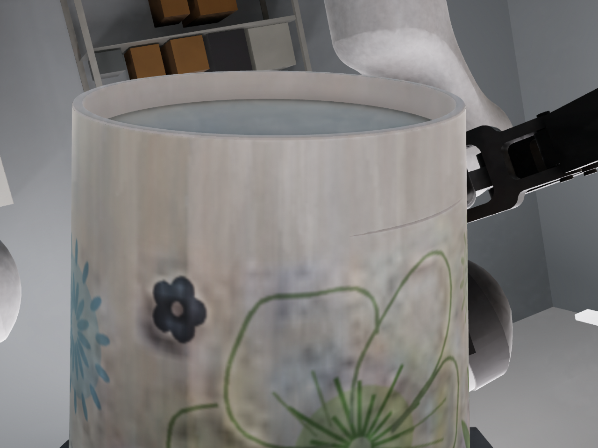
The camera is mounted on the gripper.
please estimate depth for pixel (x=367, y=415)
Give it in mm.
=> 78
Camera-to-pixel (x=265, y=418) range (mm)?
=> 75
What is the distance between the camera and pixel (x=164, y=191) (mm)?
=> 71
What is the distance between the camera and pixel (x=277, y=273) (mm)?
=> 71
Tell me the distance from the viewpoint to pixel (x=106, y=429). Give it in mm.
=> 84
Pixel (x=164, y=191) to pixel (x=106, y=429), how far (mm)?
=> 33
If I'm looking through this camera, how far away is pixel (x=379, y=249) (mm)?
=> 74
Where along the depth axis is pixel (x=352, y=262), counting from the camera (mm)?
=> 73
